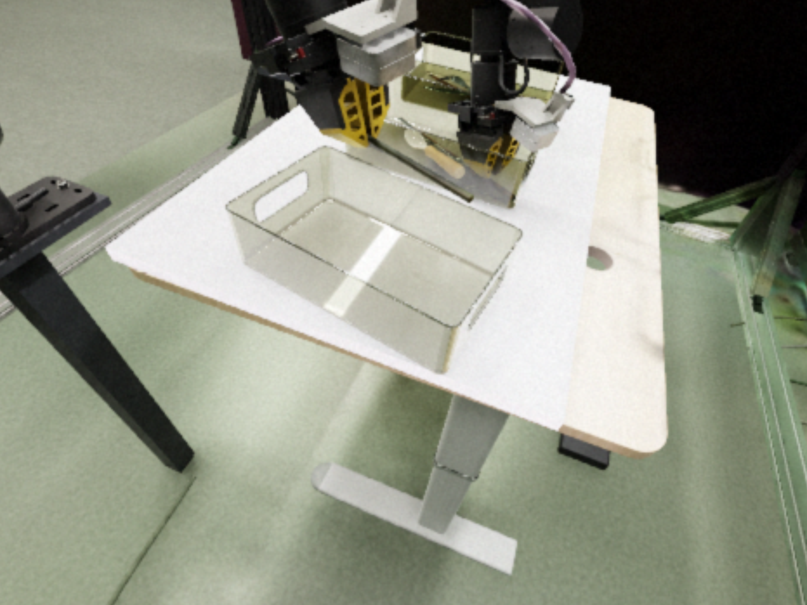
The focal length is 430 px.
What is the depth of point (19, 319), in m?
1.104
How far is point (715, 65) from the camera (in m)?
1.518
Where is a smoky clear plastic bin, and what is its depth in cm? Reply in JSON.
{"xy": [431, 292], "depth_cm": 46.4}
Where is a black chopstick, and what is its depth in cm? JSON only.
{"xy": [420, 167], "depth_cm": 35.7}
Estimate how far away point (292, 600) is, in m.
0.759
